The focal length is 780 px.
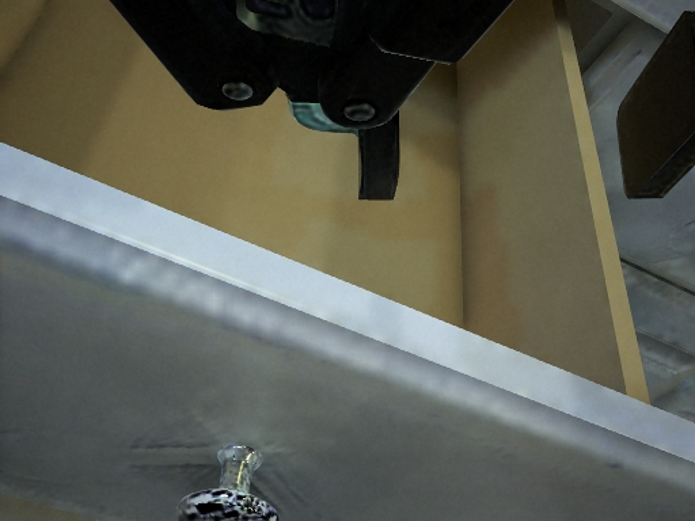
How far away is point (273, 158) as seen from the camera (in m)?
0.43

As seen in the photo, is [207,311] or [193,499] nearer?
[207,311]

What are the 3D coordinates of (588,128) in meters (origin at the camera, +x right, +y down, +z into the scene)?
(0.122, -0.067, 0.396)

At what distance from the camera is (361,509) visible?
27.0 cm

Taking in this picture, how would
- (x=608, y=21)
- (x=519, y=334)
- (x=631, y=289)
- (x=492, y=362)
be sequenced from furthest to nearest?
(x=631, y=289)
(x=608, y=21)
(x=519, y=334)
(x=492, y=362)

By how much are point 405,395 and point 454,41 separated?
0.445ft

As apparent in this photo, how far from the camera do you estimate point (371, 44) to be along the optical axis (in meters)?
0.10

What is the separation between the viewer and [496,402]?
0.720ft

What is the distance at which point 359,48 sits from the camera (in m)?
0.10

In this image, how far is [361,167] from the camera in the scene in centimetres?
14.8

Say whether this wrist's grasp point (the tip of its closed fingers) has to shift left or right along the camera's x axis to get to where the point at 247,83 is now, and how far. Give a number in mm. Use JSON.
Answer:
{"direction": "left", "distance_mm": 49}

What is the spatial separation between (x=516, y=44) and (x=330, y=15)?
409 millimetres

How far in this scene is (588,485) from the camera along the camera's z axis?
244 millimetres

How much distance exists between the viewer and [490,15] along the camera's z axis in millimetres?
91

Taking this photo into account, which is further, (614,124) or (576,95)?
(614,124)

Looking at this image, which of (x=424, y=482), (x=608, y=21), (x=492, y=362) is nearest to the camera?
(x=492, y=362)

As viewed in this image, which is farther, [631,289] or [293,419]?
[631,289]

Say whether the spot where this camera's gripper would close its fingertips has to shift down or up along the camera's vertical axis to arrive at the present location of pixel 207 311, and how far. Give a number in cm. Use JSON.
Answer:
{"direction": "down", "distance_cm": 3.4}

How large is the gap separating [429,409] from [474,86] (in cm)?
36.3

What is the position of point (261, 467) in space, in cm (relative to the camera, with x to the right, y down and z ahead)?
(-2.8, 6.7, 25.3)

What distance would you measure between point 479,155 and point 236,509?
0.32 meters

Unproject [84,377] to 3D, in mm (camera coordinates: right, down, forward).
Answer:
(-75, 33, 222)

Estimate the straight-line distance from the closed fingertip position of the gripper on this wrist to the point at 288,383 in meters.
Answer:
0.09

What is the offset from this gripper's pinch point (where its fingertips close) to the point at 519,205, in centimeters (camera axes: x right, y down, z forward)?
(5.6, -0.8, 24.3)

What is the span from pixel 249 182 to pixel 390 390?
21.6 centimetres

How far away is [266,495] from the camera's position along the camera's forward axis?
26.8cm

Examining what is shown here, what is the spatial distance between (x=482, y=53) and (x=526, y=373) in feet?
1.22
